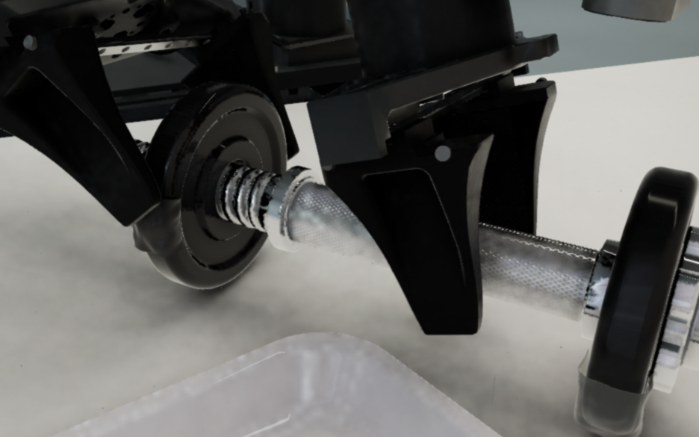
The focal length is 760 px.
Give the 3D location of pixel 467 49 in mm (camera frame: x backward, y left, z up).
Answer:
(-254, -39, 56)

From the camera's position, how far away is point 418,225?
10.25 inches

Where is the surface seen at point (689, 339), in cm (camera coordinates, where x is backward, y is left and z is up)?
(-25.1, -11.1, -4.0)

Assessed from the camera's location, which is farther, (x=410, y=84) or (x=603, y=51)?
(x=603, y=51)

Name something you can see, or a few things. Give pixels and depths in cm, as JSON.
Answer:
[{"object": "black plate", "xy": [654, 256], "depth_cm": 23.1}]

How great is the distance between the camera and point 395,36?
0.843 feet

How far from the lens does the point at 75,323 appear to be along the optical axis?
1.085ft

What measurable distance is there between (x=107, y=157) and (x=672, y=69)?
23.93 inches

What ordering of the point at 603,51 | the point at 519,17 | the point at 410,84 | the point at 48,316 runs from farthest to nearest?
the point at 519,17
the point at 603,51
the point at 48,316
the point at 410,84

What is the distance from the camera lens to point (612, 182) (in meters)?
0.488

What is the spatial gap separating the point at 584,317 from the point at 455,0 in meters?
0.117

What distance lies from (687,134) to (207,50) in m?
0.373

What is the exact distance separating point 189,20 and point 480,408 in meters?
0.234

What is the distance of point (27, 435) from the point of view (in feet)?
0.884

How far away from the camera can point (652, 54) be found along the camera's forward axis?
1026 millimetres

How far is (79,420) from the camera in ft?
0.909

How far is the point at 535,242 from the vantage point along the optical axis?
282mm

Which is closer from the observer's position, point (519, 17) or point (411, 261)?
point (411, 261)
